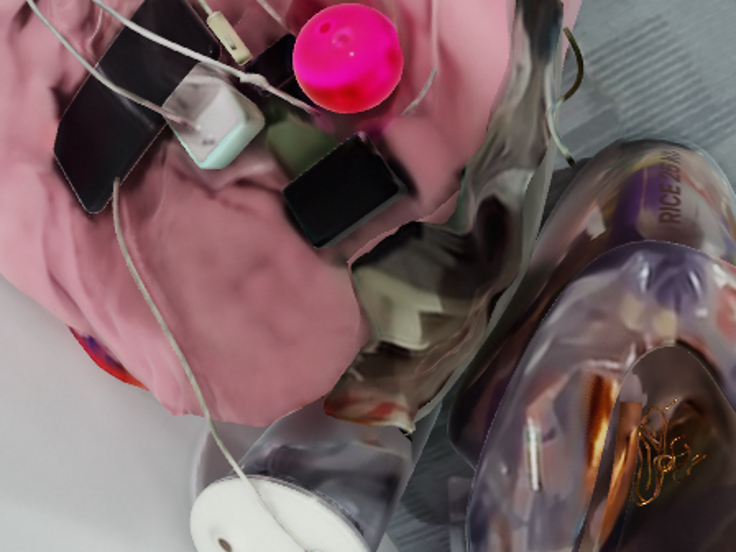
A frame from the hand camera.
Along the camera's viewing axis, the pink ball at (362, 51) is 272 mm out.
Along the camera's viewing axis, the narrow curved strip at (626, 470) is 437 mm out.
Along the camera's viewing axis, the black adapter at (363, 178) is 315 mm out.
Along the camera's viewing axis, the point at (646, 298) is 287 mm out.
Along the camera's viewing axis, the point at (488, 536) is 334 mm out.
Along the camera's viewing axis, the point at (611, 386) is 318 mm out.
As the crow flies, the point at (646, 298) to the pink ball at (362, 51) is 181 mm.
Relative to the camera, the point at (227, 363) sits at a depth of 359 mm.
